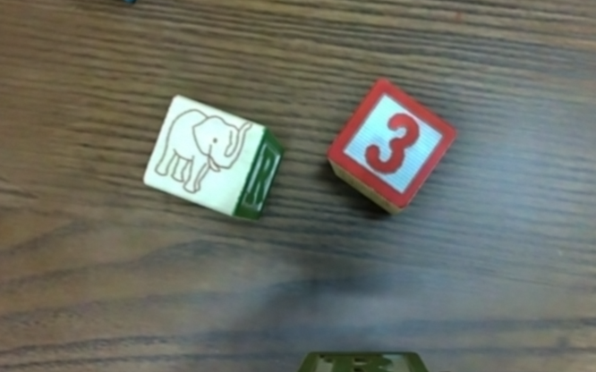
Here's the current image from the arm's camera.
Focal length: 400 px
Of the two, pixel (87, 240) and the red topped block at (373, 147), which one is farther back?
Answer: My answer is pixel (87, 240).
Under 80 mm from the camera, pixel (40, 198)?
Answer: Nope.
Could you estimate how far pixel (146, 181) is from the camera (mm)?
Answer: The depth is 134 mm.
Depth reading at pixel (361, 226) (mm)?
Answer: Somewhere near 149 mm.
What's the range from the camera to pixel (218, 171) (mm)?
Answer: Depth: 130 mm.
dist pixel (40, 198) to the red topped block at (373, 147) (mm)?
Answer: It's about 132 mm.
